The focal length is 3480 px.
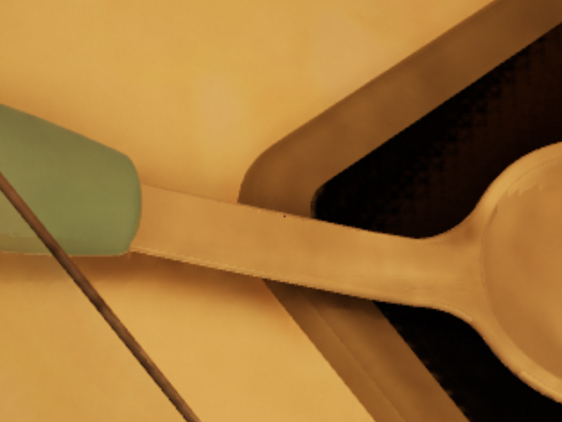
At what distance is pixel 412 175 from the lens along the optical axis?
442 millimetres

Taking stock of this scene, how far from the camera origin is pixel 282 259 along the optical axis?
1.372 feet

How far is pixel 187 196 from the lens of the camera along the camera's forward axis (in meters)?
0.417

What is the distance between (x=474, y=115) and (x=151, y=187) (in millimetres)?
55

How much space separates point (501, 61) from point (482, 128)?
12mm

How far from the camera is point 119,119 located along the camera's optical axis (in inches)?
16.93

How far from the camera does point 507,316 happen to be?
433 mm

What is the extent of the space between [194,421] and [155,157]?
2.51 inches

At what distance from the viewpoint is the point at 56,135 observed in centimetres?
41.0

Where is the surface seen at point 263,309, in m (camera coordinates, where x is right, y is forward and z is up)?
(-0.002, 0.426, -0.012)

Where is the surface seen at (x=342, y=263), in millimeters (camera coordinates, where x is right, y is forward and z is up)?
(7, 421, -6)

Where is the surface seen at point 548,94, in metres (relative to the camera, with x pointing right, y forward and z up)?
(0.035, 0.460, 0.015)

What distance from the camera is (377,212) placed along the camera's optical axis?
436 mm

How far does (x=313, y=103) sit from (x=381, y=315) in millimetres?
33

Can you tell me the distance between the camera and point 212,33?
444 millimetres

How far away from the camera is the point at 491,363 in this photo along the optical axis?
0.433m
